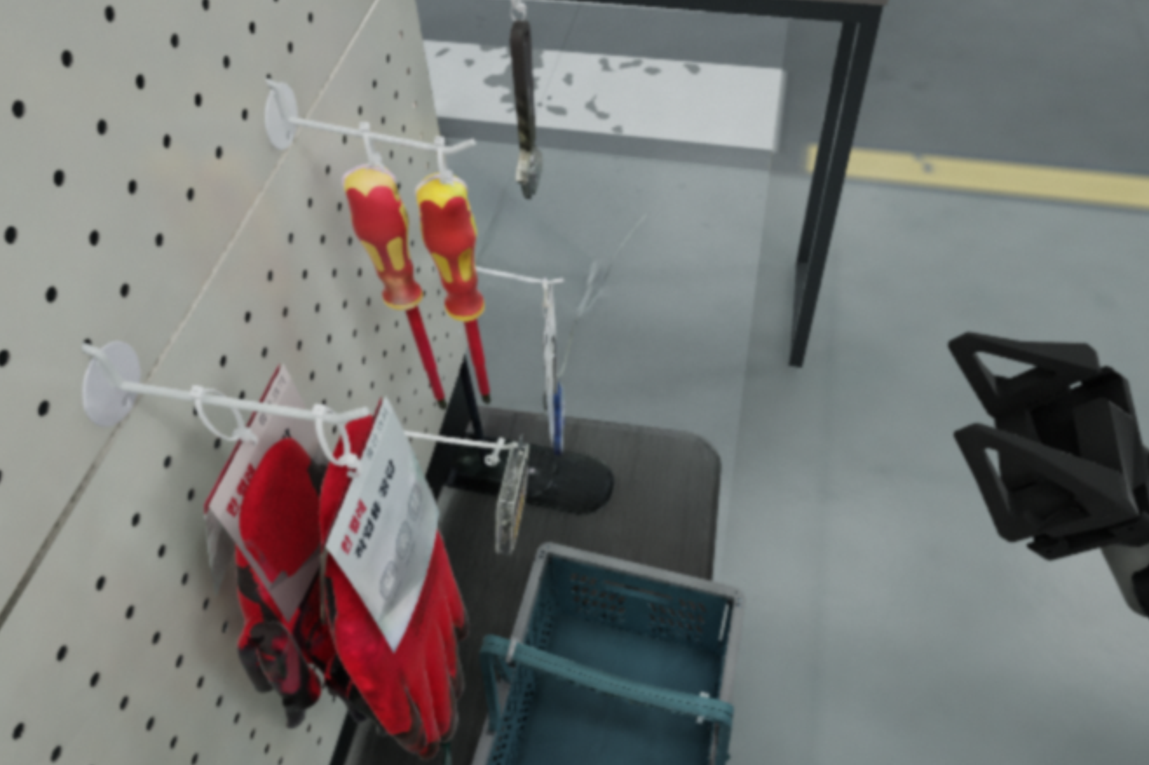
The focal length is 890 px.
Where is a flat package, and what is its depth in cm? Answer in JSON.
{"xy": [551, 379], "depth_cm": 88.9}
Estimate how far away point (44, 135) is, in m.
0.30
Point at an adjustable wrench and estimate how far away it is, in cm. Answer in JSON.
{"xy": [525, 136], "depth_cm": 64.6}
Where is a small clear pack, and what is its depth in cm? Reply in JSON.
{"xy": [506, 513], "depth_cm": 68.8}
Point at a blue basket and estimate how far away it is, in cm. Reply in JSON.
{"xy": [637, 727], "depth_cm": 89.6}
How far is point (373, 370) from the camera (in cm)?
64.0
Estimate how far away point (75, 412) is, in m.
0.34
